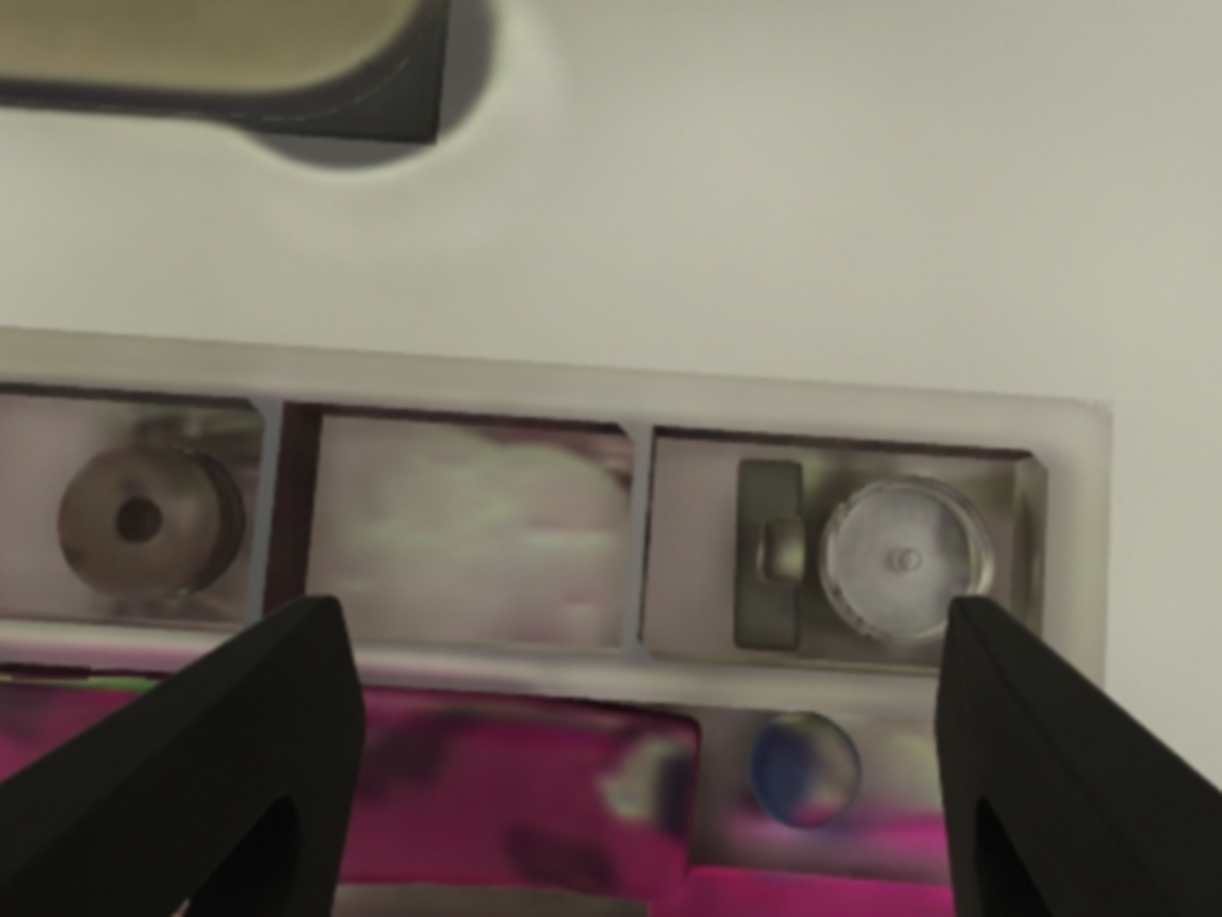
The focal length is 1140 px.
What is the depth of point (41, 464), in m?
0.155
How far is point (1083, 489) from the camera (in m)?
0.143
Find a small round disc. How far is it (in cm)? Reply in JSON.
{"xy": [826, 767], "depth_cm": 14.5}
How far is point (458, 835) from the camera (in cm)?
14.4
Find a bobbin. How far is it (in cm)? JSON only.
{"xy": [112, 524], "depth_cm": 14.6}
